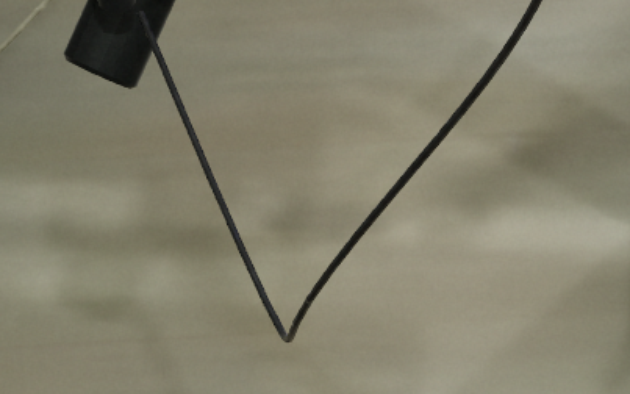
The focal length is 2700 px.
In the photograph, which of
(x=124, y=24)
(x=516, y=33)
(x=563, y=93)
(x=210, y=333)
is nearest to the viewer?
(x=516, y=33)

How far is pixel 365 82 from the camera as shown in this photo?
2817 millimetres

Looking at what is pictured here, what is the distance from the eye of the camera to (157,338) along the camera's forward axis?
2.621 m

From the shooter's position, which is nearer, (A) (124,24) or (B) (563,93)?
(A) (124,24)

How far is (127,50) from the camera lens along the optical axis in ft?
6.570

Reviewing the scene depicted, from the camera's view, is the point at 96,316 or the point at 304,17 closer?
the point at 96,316

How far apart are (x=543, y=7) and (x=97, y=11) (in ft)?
3.163

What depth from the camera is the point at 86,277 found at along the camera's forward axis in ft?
8.754

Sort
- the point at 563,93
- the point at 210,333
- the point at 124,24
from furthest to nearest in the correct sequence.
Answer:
the point at 563,93
the point at 210,333
the point at 124,24

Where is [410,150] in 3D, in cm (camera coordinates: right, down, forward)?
(9.7, -4.7, 275.9)

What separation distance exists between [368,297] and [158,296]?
8.08 inches

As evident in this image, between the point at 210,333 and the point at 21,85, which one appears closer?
the point at 210,333

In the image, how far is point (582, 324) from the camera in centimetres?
262.2

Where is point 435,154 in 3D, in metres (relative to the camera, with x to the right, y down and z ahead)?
(0.123, -0.044, 2.756)

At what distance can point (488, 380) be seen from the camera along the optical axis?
2.584 m

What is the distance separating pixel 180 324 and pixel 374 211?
1.045 metres

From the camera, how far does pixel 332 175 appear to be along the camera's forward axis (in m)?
2.741

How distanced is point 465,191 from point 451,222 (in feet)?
0.139

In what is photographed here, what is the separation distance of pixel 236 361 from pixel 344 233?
186 millimetres

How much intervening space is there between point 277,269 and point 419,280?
0.462ft

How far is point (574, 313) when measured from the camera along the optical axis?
2.630 meters

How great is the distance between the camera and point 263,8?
2.882m

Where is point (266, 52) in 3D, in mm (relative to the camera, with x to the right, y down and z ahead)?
(-51, -152, 2844)
